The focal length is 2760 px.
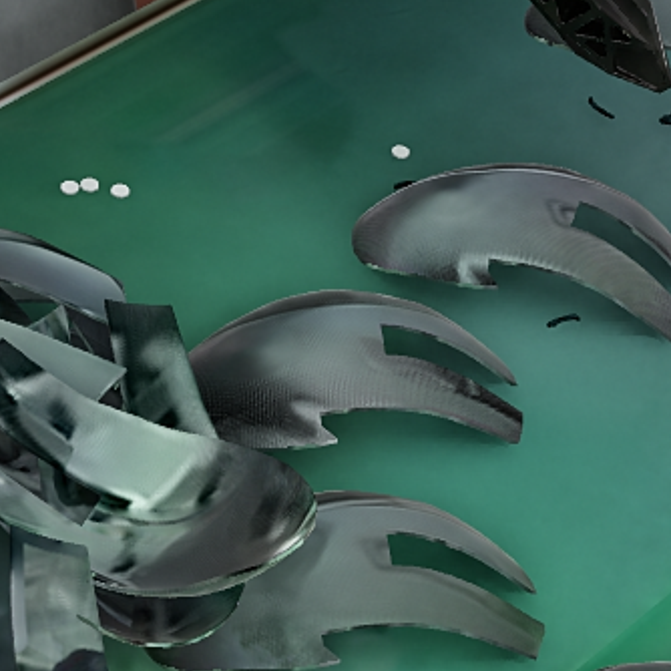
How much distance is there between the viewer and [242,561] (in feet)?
2.461

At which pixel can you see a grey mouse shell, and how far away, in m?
(539, 209), 0.904 m

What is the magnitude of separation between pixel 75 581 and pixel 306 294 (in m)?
0.166

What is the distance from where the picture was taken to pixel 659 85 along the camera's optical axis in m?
0.876

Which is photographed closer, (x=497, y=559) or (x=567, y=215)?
(x=497, y=559)

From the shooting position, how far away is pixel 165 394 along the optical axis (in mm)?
809

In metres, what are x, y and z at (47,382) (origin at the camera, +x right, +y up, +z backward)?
(-0.082, -0.014, -0.791)

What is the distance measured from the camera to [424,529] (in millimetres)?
803

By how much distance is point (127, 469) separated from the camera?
78.4 cm

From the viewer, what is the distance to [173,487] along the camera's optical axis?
2.556 feet

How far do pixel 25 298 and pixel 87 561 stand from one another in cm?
11.7

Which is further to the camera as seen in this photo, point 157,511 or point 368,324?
point 368,324

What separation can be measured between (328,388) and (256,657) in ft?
0.330

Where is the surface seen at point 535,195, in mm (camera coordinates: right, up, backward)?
(66, 46, -909)

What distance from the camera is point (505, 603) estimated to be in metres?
0.802

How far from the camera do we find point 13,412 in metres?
0.784

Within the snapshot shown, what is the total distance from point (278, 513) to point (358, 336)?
11.0 centimetres
